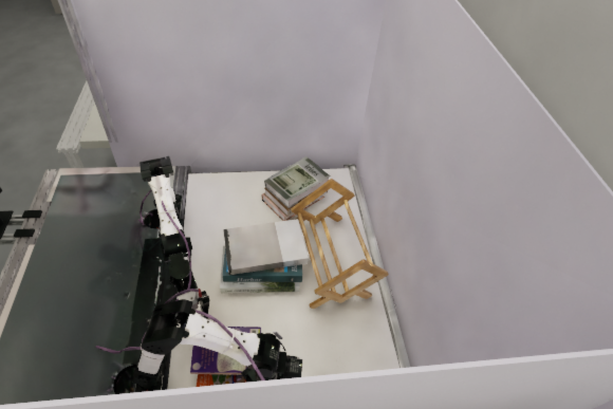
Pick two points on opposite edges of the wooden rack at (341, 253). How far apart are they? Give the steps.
Physical size ≈ 40.4 cm
Edges: (328, 180), (350, 297)
Size in the image = √((350 − 328)² + (297 − 180)²) = 119 px
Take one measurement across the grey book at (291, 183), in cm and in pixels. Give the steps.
Physical size ≈ 22.2 cm
Edges: (274, 195), (318, 165)
Size in the image = √((318 − 274)² + (195 − 165)²) = 53 px
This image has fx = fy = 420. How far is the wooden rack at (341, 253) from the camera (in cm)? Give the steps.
Distance from the camera = focal length × physical size ÷ size in the image = 420 × 40.4 ÷ 119 = 142.6 cm
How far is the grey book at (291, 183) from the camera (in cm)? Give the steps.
Distance from the camera = focal length × physical size ÷ size in the image = 420 × 22.2 ÷ 53 = 175.9 cm
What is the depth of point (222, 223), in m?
1.647
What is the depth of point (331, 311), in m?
1.411
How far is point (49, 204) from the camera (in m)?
1.682
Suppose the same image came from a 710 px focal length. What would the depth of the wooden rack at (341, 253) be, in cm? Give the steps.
Distance from the camera = focal length × physical size ÷ size in the image = 710 × 40.4 ÷ 119 = 241.0 cm
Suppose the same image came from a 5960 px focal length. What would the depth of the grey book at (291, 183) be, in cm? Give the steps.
Distance from the camera = focal length × physical size ÷ size in the image = 5960 × 22.2 ÷ 53 = 2496.5 cm
